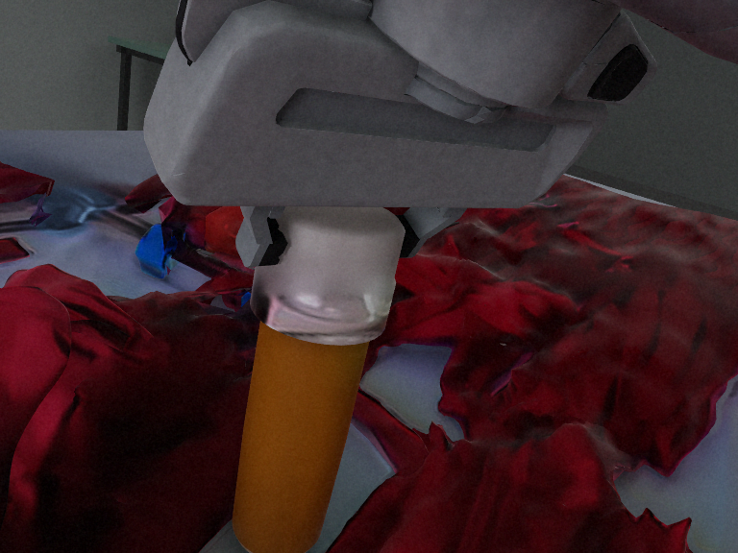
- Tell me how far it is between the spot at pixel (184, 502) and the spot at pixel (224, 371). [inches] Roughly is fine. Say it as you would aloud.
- Five inches
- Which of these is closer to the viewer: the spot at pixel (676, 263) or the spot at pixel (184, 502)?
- The spot at pixel (184, 502)
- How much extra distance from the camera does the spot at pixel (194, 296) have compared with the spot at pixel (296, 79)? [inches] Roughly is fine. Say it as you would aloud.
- Thirteen inches
